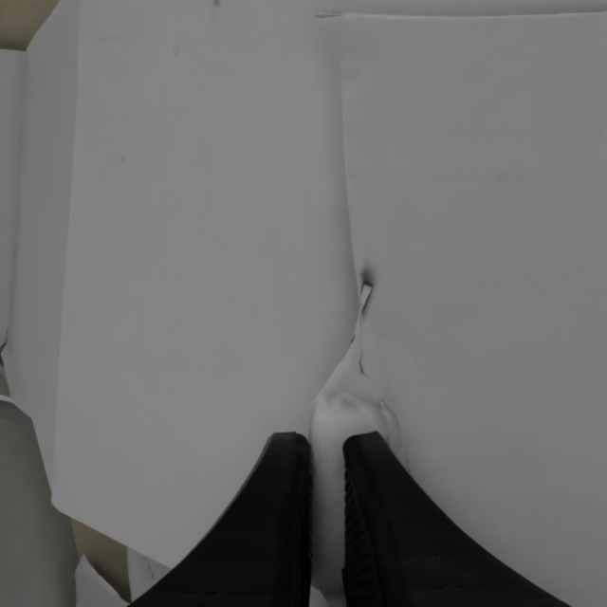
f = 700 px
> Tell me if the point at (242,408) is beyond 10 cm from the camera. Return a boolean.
true
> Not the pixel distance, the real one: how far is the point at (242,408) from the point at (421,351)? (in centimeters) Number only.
7.1
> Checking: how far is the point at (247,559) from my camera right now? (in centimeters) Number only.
8.0
